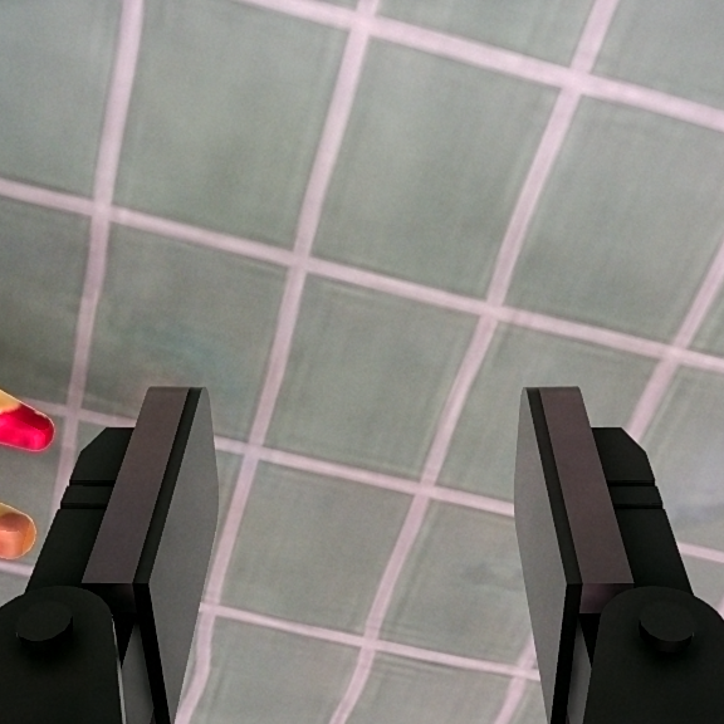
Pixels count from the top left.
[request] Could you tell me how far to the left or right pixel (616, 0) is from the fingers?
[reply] Right by 4.1 cm.
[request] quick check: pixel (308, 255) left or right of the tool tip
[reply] Left.
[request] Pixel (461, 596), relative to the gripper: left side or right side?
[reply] Right.
